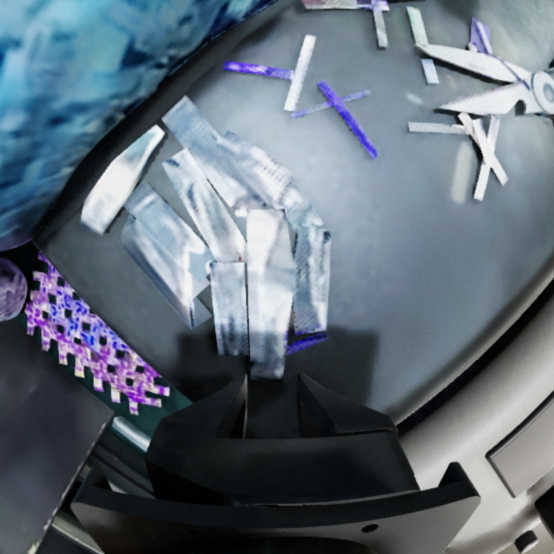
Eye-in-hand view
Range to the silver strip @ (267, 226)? approx. 14 centimeters
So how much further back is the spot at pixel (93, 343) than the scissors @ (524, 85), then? approx. 26 centimeters
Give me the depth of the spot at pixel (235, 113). approx. 13 centimeters
